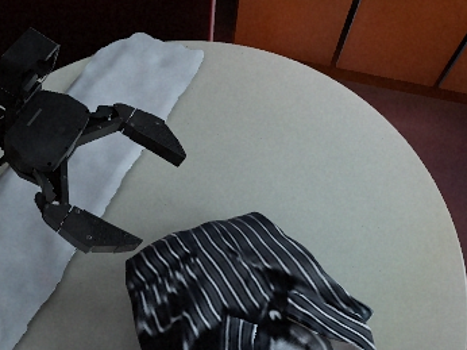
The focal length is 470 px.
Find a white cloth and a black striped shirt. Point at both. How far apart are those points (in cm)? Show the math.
White cloth: pixel (22, 253), depth ≈ 62.7 cm
Black striped shirt: pixel (242, 338), depth ≈ 49.6 cm
Gap in the image plane ≈ 30.2 cm
Depth gap = 62.7 - 49.6 = 13.1 cm
Straight-line distance = √(gap in the image plane² + depth gap²) = √(30.2² + 13.1²) = 32.9 cm
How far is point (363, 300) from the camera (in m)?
0.646
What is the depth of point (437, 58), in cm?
168.5
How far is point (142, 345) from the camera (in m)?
0.508
